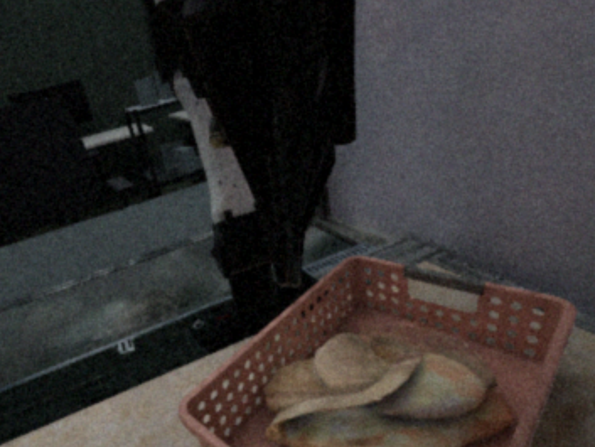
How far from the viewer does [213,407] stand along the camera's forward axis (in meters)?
0.334

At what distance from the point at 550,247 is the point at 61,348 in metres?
0.707

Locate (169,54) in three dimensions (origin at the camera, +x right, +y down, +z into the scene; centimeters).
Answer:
(-16.0, -20.4, 45.1)

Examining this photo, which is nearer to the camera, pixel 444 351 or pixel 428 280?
pixel 444 351

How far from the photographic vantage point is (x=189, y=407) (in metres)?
0.309

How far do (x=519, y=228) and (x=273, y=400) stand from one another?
38.7cm

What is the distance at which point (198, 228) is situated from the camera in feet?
3.160

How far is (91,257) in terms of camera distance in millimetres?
882

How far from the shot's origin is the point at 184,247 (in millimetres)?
871

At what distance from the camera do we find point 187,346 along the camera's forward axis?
507 mm

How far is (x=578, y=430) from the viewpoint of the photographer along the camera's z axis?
1.196 feet

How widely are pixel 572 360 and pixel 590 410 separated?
0.198 feet

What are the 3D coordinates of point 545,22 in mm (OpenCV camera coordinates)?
(236, -200, 465)

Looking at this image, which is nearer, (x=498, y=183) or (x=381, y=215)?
(x=498, y=183)

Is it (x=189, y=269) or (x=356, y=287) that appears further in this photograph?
(x=189, y=269)

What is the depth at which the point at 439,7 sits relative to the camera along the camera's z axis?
550 millimetres

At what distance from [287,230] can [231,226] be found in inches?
11.54
